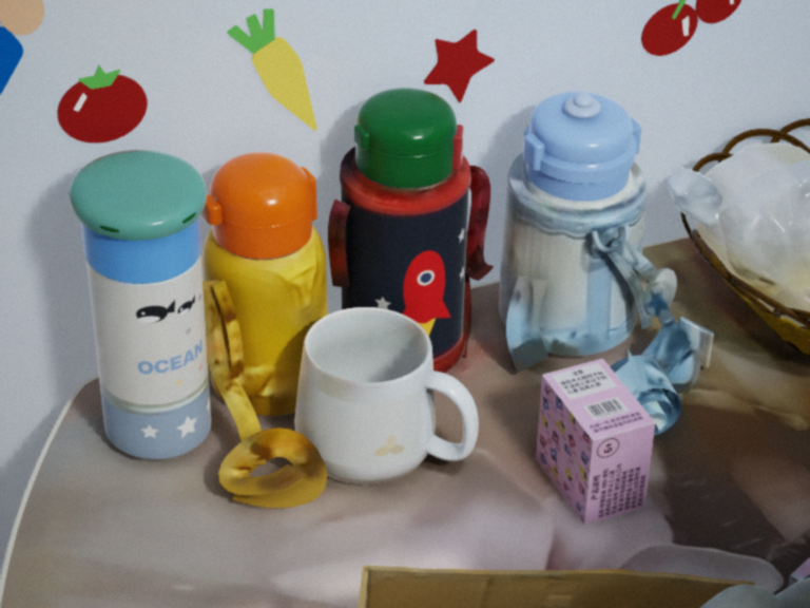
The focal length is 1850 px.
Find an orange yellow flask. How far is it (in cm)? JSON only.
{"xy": [257, 292], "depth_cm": 116.9}
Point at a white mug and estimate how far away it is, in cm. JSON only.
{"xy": [365, 374], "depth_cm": 122.7}
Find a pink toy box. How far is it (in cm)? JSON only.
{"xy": [579, 458], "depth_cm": 113.7}
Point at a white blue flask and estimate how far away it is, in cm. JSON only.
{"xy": [149, 344], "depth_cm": 113.5}
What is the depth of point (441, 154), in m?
1.175
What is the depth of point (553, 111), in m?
1.222
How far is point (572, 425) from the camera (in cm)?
113.6
